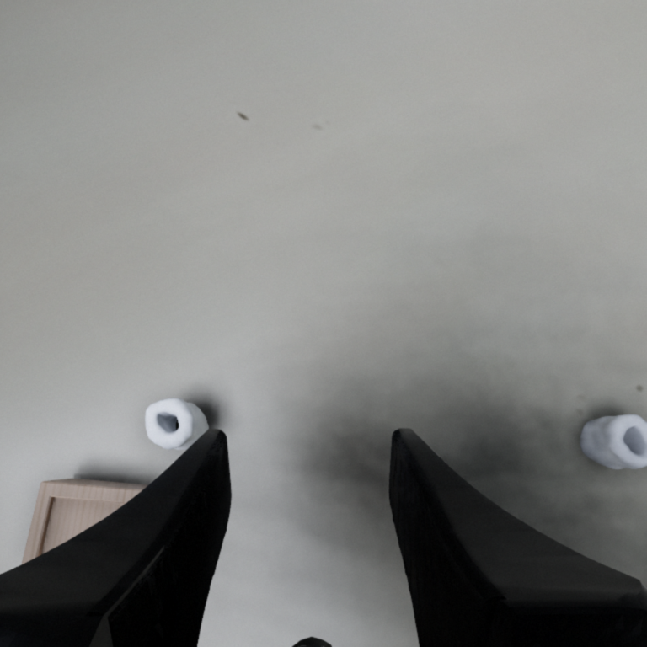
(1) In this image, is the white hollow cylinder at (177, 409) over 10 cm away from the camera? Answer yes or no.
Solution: yes
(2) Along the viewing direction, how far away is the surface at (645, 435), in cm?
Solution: 16.3
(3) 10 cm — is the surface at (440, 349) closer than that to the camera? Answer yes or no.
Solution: no
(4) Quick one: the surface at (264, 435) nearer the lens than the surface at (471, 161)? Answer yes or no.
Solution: yes
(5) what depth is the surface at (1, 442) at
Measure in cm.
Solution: 18.7
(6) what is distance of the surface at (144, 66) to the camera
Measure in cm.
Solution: 23.8
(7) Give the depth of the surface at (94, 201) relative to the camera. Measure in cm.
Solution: 21.7
